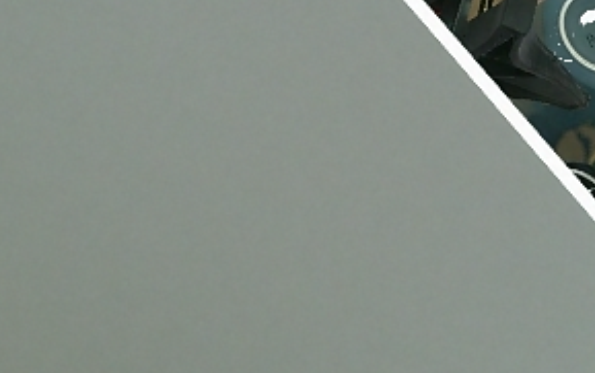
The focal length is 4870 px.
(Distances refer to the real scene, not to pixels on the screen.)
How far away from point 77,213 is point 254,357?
0.088m

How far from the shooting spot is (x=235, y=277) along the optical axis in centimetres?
163.1

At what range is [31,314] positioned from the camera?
1754mm

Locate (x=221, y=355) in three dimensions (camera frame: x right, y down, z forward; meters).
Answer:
(-0.026, 0.058, 1.666)

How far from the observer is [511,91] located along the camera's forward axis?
85.98 inches

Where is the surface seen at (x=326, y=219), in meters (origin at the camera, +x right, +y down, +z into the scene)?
(0.009, 0.011, 1.569)

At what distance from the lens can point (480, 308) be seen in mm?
1528

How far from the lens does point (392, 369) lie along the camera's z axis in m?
1.587

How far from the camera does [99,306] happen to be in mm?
1713

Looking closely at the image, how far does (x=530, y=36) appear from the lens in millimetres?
2126

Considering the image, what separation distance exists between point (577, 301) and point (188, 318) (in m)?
0.222

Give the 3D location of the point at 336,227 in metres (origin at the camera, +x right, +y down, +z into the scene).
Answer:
(0.013, 0.013, 1.567)

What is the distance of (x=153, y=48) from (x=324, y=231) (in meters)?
0.084

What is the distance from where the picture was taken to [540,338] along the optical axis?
1.511 meters

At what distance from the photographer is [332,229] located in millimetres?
1569
